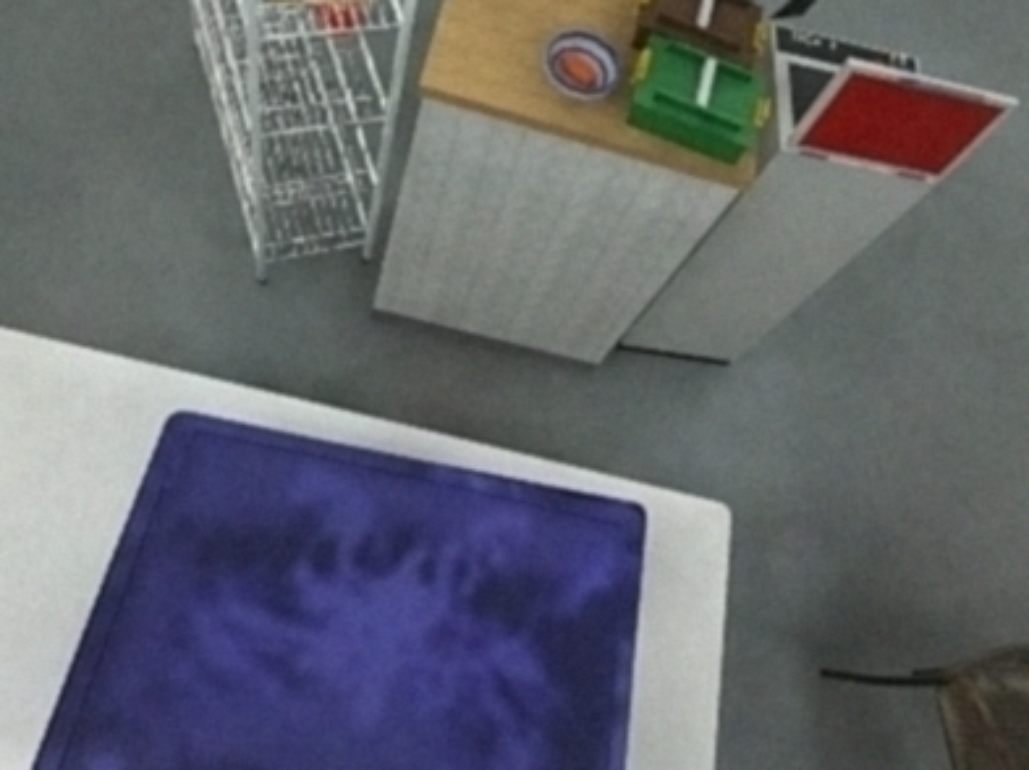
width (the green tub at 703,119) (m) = 0.16
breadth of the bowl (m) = 0.12
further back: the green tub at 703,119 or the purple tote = green tub
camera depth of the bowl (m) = 1.56
